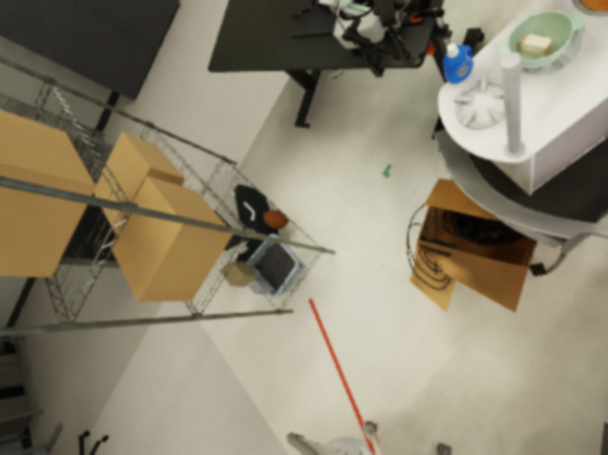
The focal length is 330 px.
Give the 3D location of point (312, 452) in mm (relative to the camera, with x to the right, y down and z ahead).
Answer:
(24, 622, 894)

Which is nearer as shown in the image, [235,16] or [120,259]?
[120,259]

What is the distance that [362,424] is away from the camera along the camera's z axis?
1.753 m

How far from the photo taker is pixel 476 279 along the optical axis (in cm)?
127.8

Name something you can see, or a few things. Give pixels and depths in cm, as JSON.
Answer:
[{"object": "light green pan", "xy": [540, 24], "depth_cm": 73.4}, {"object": "blue bottle", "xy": [463, 64], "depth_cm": 80.1}]

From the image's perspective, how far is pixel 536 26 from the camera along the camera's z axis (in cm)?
73.9

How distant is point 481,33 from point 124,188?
2.008 m

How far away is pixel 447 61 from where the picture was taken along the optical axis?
793 millimetres

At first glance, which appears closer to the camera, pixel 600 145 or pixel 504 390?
pixel 600 145

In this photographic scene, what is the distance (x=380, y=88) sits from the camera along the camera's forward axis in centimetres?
202.6

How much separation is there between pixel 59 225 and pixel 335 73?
1881mm

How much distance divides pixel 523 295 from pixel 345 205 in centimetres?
103.8

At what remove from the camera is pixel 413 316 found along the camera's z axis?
1.693m

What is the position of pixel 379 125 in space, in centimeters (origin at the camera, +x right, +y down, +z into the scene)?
(46.5, -62.5, 199.0)

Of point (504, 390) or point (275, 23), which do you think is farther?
point (275, 23)

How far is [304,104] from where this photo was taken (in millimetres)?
2256

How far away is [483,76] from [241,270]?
1.469 m

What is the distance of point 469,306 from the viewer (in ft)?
5.095
